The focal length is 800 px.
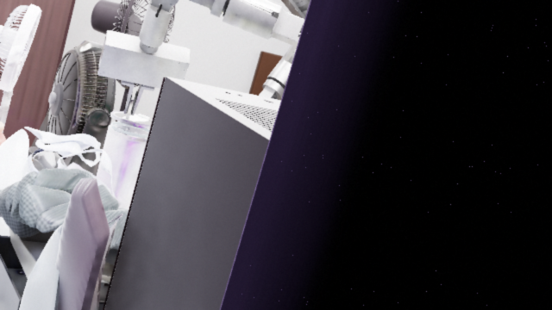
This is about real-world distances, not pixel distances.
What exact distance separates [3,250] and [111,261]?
0.640 ft

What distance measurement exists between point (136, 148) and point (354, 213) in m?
1.050

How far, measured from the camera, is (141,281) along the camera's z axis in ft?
3.636

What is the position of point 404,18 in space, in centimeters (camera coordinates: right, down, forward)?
(10.5, -11.1, 65.2)

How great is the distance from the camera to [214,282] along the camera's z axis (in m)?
0.940

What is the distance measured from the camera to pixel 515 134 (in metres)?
0.777

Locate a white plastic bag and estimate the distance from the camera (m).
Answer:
[82, 144], 1.619 m

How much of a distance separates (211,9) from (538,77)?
819mm

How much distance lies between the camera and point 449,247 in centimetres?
78.2

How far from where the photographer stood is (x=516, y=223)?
0.801 m

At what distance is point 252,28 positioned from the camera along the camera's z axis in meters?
1.475

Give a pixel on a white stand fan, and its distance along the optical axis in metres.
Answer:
(9, 41), 1.851 metres

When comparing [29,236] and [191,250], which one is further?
[29,236]

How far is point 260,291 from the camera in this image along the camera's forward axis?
2.256ft

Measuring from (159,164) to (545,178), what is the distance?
533 mm

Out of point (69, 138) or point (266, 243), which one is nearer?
point (266, 243)

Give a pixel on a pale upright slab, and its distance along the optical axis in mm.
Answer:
(80,220), 1055 mm

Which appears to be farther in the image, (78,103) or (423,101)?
(78,103)

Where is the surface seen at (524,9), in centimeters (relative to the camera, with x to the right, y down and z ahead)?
(22.5, -13.1, 72.3)

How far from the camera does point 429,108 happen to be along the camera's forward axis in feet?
2.337
